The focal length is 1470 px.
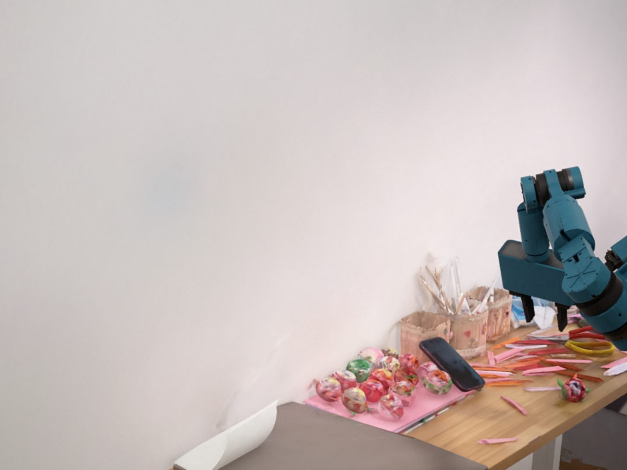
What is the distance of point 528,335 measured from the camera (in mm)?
3298

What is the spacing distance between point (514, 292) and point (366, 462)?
0.410 meters

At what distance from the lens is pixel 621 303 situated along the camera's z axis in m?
2.259

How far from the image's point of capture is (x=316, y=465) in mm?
2604

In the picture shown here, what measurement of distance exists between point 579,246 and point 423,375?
0.736 metres

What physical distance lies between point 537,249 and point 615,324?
338mm

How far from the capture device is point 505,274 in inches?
104.88

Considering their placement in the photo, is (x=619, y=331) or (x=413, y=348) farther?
(x=413, y=348)

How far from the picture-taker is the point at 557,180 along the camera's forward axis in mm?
2500

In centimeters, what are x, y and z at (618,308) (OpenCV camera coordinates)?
(46.7, 11.2, 225.8)

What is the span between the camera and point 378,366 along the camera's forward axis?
297.7 centimetres

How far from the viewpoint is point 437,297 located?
10.309ft

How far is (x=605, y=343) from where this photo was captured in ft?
10.603

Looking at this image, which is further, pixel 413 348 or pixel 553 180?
pixel 413 348

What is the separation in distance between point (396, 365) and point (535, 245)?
1.699ft

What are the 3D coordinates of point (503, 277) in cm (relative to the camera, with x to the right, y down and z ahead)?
(34.4, 7.6, 267.1)

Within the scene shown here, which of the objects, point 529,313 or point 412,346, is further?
point 412,346
